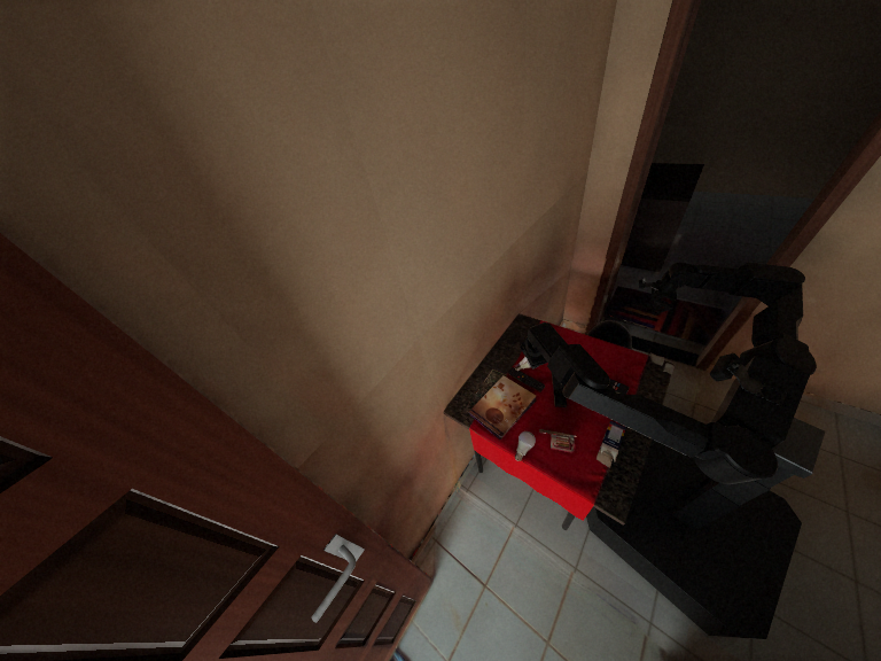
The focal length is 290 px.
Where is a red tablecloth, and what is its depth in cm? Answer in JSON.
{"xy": [575, 476], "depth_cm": 96.0}
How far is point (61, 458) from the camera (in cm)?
26.4
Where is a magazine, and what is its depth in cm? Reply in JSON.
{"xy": [515, 397], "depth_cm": 119.1}
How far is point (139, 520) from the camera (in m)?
0.332
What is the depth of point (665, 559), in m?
1.160
